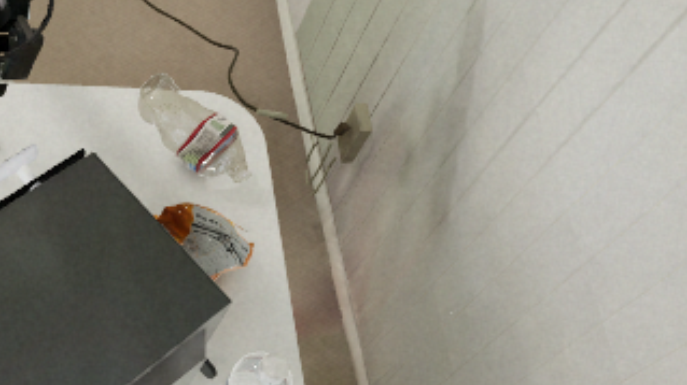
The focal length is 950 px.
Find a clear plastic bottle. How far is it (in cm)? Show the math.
Position in the image: (162, 104)
Edge pixels: (138, 93), (251, 174)
Span in the image = sqrt((251 - 138)^2 + (174 - 93)^2) = 139 px
True span: about 17.0 cm
Distance from the camera = focal length * true span / span in the image = 950 * 17.0 / 139 = 116.2 cm
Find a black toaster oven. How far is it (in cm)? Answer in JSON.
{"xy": [76, 345], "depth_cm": 83.3}
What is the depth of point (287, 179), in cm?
212.0
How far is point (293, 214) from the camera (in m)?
2.088
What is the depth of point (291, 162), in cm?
214.1
